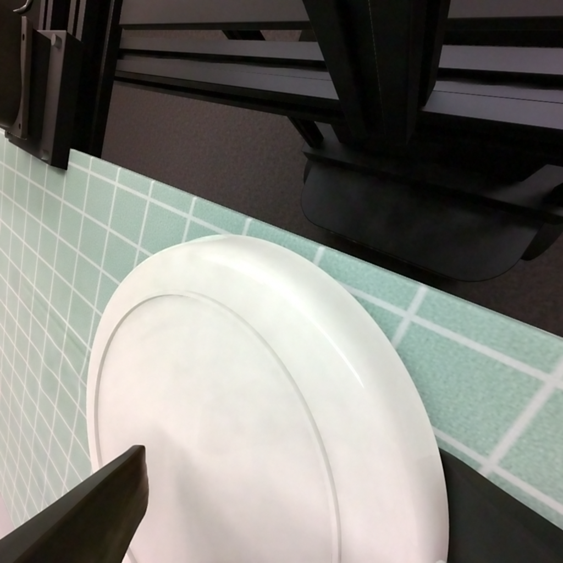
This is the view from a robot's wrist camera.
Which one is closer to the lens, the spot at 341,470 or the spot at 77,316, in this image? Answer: spot at 341,470
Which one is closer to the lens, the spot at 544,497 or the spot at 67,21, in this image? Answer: spot at 544,497
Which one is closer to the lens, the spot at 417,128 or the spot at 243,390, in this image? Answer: spot at 243,390
